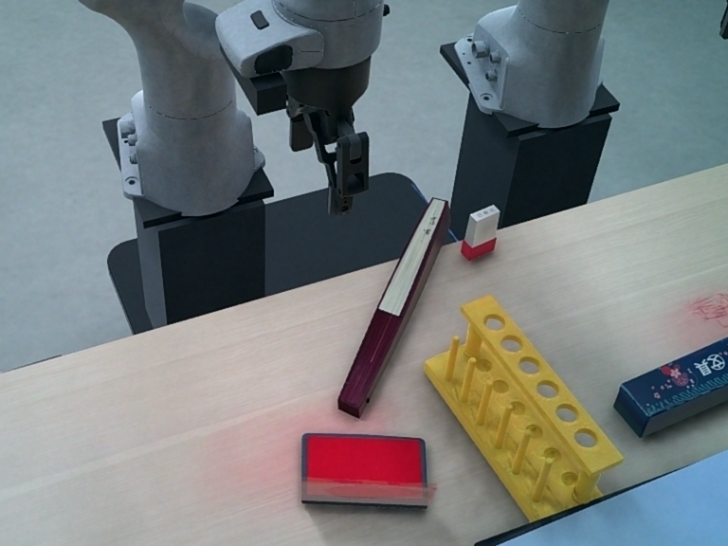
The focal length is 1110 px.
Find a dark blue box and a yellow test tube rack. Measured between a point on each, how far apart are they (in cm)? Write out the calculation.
Dark blue box: at (710, 385), depth ≈ 114.5 cm
Yellow test tube rack: at (518, 440), depth ≈ 112.8 cm
Offset in the image plane ≈ 20.9 cm
Depth offset = 114.5 - 112.8 = 1.7 cm
Total distance = √(offset in the image plane² + depth offset²) = √(20.9² + 1.7²) = 21.0 cm
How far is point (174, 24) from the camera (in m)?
1.177
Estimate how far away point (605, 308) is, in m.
1.270
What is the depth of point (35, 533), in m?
1.079
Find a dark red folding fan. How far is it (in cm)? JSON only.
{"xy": [396, 320], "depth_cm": 123.3}
